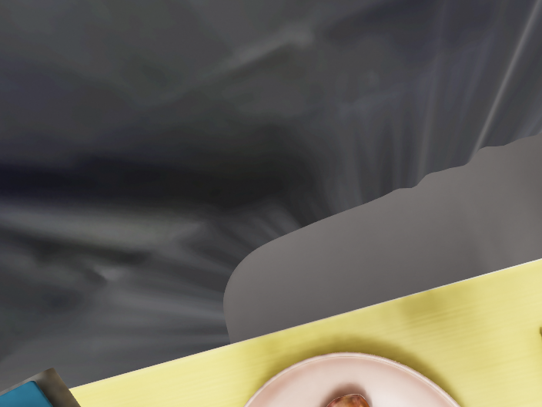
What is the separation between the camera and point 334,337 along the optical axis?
0.772ft

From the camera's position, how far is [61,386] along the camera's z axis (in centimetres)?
10.2

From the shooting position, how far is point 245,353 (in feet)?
0.859

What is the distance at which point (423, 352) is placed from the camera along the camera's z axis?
20.0cm

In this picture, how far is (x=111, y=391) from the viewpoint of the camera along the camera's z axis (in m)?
0.299

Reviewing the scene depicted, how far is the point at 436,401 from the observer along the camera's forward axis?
6.86 inches
